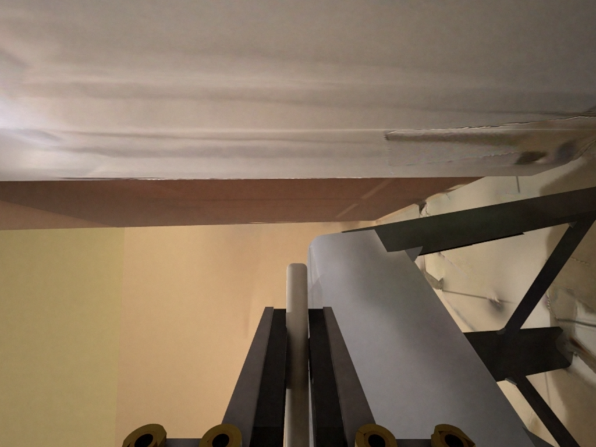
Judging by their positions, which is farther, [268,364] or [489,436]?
[489,436]

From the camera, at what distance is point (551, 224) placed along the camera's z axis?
269mm

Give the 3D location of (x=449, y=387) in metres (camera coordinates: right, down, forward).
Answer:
(0.078, 0.085, 0.146)

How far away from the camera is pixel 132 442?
6.7cm

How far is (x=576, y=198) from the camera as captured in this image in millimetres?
292

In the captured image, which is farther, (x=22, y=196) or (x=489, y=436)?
(x=22, y=196)

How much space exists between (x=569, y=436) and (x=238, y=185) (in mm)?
698

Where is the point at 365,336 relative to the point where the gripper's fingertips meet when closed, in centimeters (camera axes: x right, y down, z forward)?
(4.1, 1.6, 3.0)

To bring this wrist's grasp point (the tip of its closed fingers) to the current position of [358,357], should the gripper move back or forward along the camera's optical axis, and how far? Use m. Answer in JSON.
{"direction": "forward", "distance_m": 0.019}

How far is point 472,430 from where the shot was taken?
5.10 inches

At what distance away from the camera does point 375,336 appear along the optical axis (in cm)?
17.3

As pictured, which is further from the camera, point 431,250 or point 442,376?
point 431,250

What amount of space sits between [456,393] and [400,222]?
0.529ft

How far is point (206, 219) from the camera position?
3.779 feet

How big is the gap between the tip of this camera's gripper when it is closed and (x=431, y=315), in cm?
9.6

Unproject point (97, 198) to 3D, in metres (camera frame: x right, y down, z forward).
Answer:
(-0.527, -0.067, 0.742)

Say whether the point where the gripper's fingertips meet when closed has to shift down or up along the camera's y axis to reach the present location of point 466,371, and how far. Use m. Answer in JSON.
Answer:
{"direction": "down", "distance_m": 0.026}

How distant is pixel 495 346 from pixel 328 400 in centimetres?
53.8

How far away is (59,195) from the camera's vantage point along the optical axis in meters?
0.705

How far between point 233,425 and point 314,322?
2.51 inches

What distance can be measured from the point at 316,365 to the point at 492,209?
0.890 ft

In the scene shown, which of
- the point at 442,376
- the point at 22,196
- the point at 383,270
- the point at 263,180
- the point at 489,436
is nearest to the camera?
the point at 489,436

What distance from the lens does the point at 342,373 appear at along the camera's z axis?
0.096m

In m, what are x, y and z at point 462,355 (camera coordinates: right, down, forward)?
(0.093, 0.075, 0.160)

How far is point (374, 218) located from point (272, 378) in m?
1.263

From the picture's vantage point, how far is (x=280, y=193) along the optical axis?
768mm

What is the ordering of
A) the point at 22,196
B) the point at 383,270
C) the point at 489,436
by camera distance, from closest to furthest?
the point at 489,436
the point at 383,270
the point at 22,196
